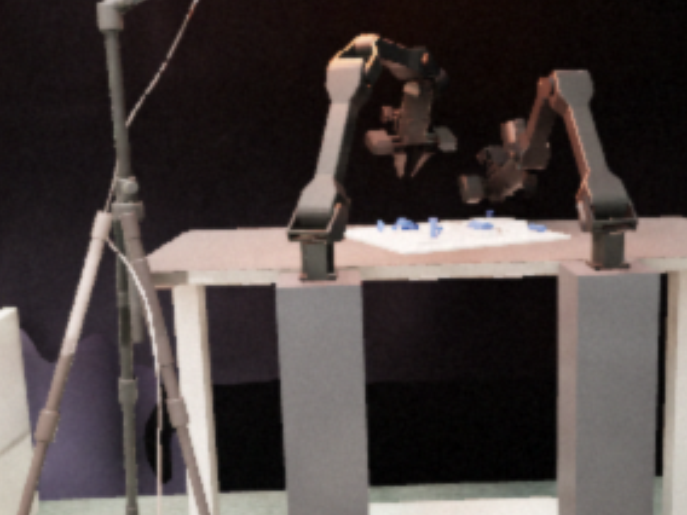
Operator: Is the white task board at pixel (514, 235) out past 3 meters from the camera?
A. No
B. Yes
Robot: A. No
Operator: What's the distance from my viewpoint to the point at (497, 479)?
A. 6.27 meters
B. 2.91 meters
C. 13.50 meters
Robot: B. 2.91 meters
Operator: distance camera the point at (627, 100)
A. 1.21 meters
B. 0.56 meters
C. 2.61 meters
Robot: C. 2.61 meters
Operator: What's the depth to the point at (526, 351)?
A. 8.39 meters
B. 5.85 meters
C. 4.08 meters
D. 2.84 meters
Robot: D. 2.84 meters
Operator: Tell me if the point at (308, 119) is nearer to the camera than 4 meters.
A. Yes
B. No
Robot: A. Yes
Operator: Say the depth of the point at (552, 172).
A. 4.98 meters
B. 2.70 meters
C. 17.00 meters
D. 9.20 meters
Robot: B. 2.70 meters
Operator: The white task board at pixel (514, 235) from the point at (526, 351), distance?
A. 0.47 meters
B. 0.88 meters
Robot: B. 0.88 meters
